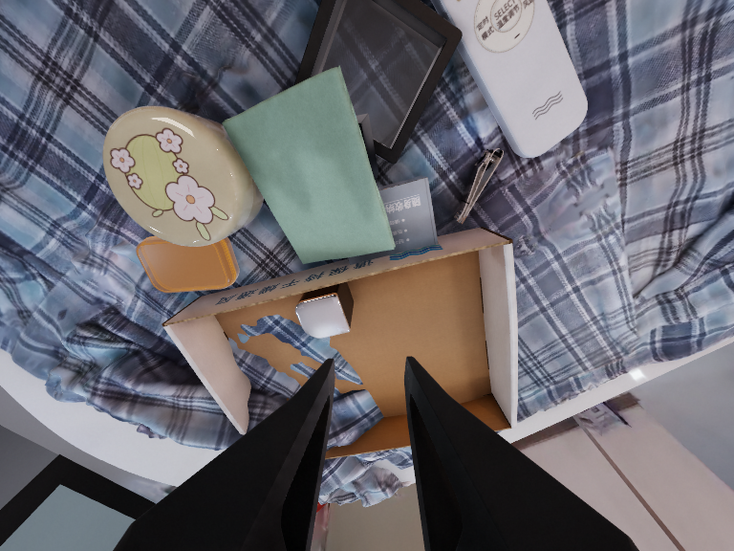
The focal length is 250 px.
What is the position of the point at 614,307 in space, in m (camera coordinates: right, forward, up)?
(0.217, 0.218, -0.028)

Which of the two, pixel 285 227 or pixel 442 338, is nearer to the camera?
pixel 285 227

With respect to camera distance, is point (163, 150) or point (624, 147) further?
point (624, 147)

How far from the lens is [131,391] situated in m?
0.220

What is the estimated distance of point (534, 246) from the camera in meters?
0.195

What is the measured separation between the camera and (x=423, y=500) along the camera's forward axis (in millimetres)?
77

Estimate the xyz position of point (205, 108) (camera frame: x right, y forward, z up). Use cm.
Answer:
(-10.0, 15.5, 10.4)

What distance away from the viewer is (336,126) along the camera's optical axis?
12.1cm

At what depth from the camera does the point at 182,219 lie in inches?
5.68

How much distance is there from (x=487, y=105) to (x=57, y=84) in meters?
0.267

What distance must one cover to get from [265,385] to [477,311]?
217 millimetres

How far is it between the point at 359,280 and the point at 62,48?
9.04 inches

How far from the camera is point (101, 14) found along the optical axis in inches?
5.53

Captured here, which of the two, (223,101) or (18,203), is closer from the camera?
(223,101)

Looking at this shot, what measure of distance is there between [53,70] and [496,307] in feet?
1.077

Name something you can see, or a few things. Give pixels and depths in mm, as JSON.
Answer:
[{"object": "cardboard tray box", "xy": [460, 305], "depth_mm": 216}, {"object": "silver nail clipper", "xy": [468, 200], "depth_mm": 174}, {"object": "green rectangular slab", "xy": [315, 137], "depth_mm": 126}]

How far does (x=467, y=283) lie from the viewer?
0.205 meters

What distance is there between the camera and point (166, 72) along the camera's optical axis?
0.150 meters
